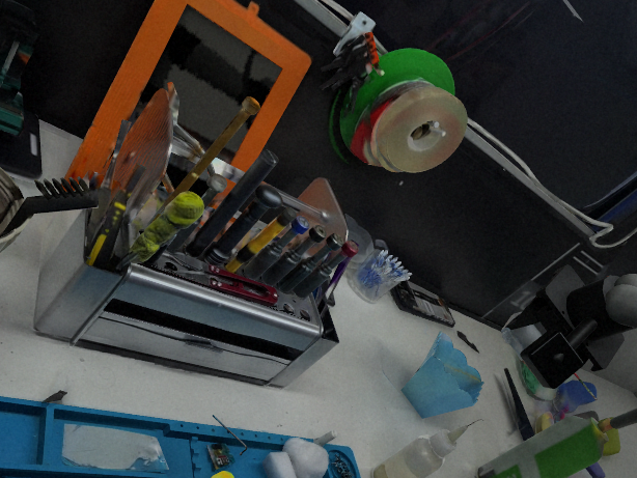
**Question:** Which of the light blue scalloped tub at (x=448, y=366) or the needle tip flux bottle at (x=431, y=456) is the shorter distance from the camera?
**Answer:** the needle tip flux bottle

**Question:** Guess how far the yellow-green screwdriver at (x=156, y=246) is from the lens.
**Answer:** around 386 millimeters

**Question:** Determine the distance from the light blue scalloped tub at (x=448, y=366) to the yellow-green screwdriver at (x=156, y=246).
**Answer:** around 497 millimeters

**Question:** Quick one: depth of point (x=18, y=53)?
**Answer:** around 490 millimeters

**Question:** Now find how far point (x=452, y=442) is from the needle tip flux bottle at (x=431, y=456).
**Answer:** around 25 millimeters

